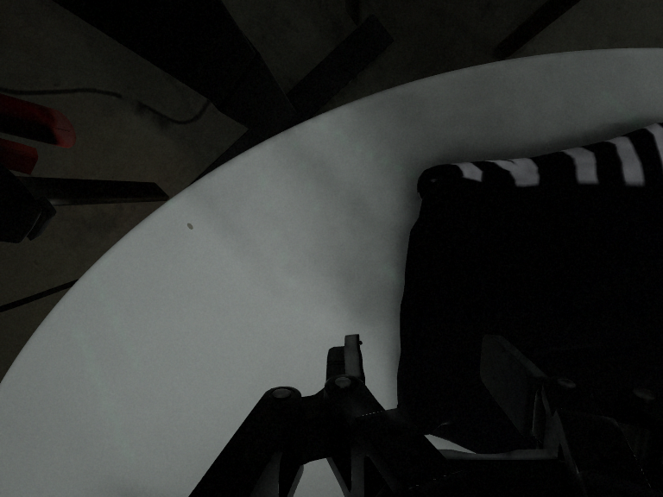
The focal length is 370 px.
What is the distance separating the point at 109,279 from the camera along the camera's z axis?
8.52 inches

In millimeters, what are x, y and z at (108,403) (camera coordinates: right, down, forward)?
(-139, 97, 230)

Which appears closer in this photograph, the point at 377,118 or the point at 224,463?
the point at 224,463

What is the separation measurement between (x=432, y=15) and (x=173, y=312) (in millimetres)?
890

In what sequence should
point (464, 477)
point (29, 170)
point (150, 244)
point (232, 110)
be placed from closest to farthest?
point (464, 477) < point (29, 170) < point (150, 244) < point (232, 110)

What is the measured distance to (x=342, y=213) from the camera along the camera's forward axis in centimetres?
20.7

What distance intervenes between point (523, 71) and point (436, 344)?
15.0cm

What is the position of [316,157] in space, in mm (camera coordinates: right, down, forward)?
(-8, -50, 202)

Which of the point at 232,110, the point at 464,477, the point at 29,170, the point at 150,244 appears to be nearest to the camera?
the point at 464,477

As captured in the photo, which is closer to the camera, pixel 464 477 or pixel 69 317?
pixel 464 477

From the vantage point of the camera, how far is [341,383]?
0.363 ft

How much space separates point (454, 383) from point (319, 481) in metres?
0.112

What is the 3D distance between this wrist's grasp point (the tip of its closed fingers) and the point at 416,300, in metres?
0.042

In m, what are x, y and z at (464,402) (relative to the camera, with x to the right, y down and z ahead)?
(0.073, 0.085, 0.203)

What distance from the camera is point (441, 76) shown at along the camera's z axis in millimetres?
194

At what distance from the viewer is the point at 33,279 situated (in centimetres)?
94.9

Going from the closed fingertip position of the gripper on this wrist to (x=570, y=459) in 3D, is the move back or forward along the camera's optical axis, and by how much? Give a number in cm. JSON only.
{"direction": "back", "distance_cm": 8.4}

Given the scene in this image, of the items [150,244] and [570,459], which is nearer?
[570,459]

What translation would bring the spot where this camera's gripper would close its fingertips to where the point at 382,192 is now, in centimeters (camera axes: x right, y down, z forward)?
(-1.0, -7.7, 4.4)

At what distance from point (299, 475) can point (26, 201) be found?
0.157 metres

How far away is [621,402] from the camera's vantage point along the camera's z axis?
0.105 m

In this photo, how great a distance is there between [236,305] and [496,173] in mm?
157

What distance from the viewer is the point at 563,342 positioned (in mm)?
188

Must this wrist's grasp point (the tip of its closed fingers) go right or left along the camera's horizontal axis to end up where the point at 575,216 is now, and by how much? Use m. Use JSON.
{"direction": "right", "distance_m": 0.076}

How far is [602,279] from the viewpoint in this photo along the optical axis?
0.578 feet

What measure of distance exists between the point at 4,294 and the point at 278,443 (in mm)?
1210

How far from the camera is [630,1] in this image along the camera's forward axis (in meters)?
0.815
